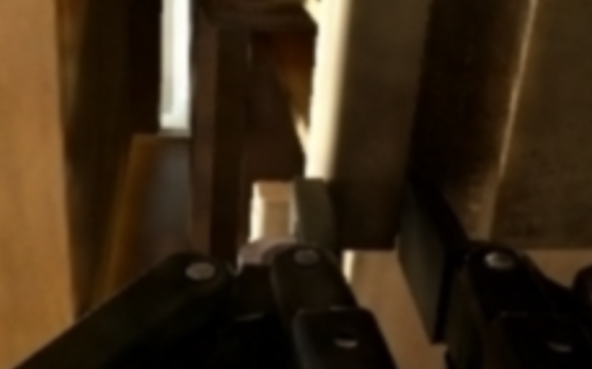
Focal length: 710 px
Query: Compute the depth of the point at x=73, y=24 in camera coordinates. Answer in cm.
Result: 84.6 cm
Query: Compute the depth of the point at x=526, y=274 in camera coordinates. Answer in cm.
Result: 12.6 cm
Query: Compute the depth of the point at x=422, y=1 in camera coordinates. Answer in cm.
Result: 15.1 cm
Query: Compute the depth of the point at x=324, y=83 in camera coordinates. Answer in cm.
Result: 16.0 cm
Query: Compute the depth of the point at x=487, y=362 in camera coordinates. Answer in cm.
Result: 11.2 cm
